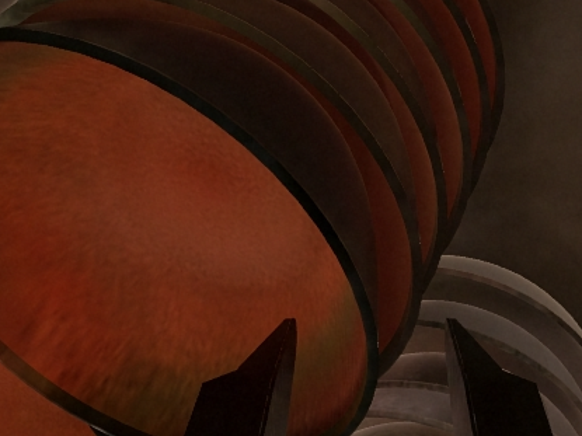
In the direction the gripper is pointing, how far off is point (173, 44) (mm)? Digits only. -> 6
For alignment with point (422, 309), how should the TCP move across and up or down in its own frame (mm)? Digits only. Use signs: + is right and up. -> 19, -64
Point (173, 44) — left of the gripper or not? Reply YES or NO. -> YES.
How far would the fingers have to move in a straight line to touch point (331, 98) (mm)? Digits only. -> 49
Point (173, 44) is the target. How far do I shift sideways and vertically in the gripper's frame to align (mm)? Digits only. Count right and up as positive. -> -37, 58
